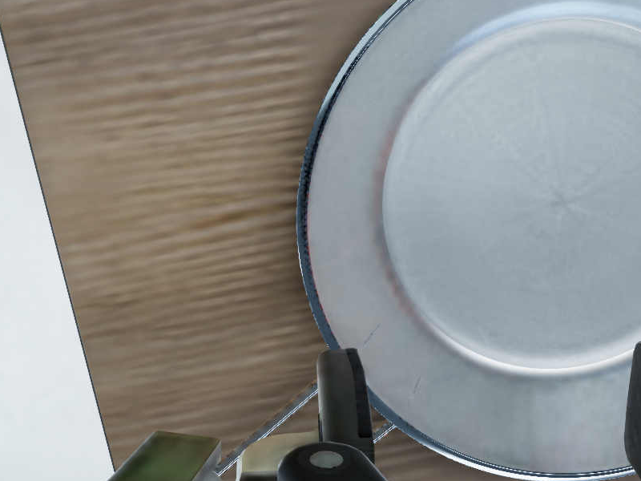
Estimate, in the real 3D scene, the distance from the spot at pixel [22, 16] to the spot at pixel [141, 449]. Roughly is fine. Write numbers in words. fifteen centimetres
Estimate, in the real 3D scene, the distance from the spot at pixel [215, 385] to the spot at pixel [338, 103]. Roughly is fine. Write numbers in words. nine centimetres
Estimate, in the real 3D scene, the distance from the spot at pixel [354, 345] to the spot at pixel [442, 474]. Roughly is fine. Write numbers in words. six centimetres
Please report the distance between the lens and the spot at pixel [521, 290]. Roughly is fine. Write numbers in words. twenty-six centimetres
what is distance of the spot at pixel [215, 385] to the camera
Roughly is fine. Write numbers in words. twenty-six centimetres
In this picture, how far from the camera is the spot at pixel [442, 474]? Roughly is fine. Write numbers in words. twenty-seven centimetres
